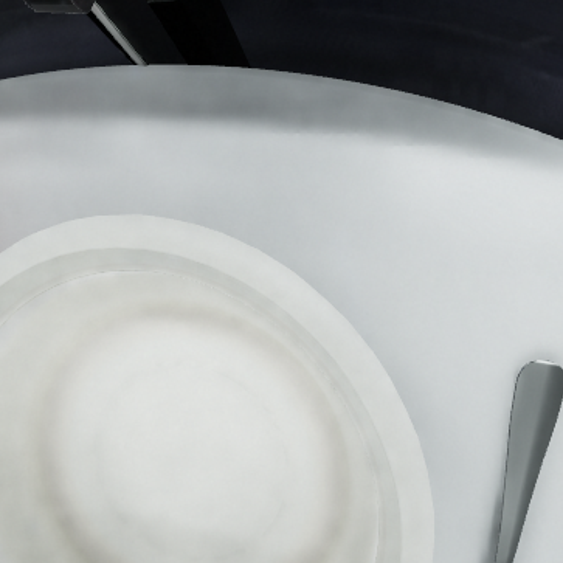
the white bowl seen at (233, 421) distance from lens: 169 mm
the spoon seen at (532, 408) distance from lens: 157 mm
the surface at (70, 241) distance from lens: 121 mm
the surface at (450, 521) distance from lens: 162 mm
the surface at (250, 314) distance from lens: 149 mm
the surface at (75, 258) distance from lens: 124 mm
